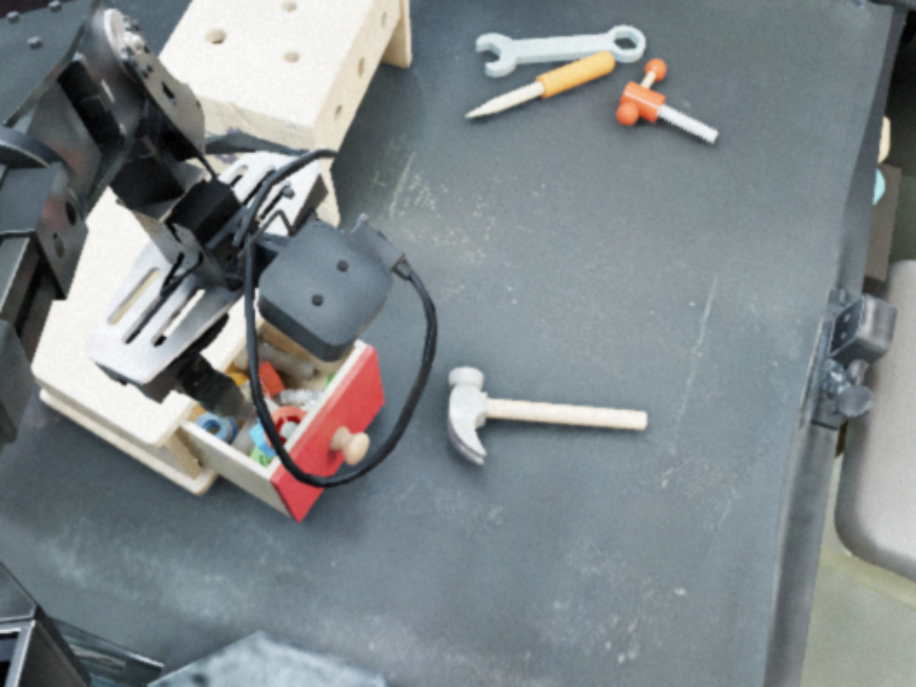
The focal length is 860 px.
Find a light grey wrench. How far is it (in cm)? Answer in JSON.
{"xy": [514, 51], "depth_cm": 80.7}
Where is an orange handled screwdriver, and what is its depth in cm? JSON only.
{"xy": [559, 82], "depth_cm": 78.9}
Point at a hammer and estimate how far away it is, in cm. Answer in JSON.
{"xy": [462, 399], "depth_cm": 65.0}
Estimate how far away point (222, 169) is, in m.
0.690
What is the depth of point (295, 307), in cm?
37.4
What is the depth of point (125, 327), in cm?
41.8
